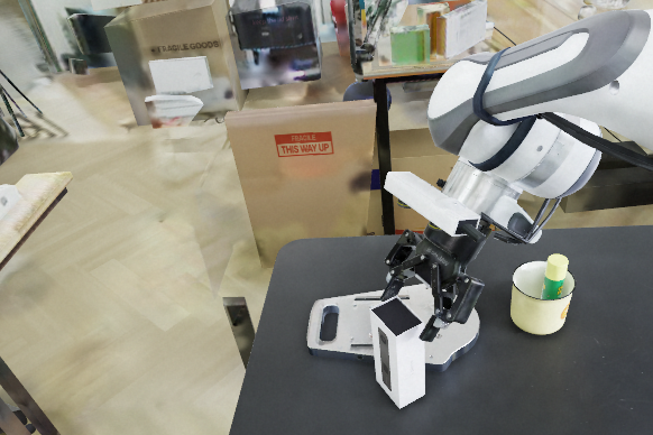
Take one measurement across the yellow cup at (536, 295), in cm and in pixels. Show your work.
Physical size ≈ 8.8 cm
Edges: (512, 288), (568, 306)
Size in the image = √((568 - 512)² + (306 - 288)²) = 59 px
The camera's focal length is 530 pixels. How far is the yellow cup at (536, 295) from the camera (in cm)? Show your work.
Depth = focal length × physical size / size in the image = 530 × 8.8 / 59 = 79.1 cm
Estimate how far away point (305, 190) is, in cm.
199.8
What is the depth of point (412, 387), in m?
0.76
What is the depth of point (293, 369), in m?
0.86
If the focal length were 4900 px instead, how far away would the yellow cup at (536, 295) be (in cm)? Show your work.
Depth = focal length × physical size / size in the image = 4900 × 8.8 / 59 = 730.8 cm
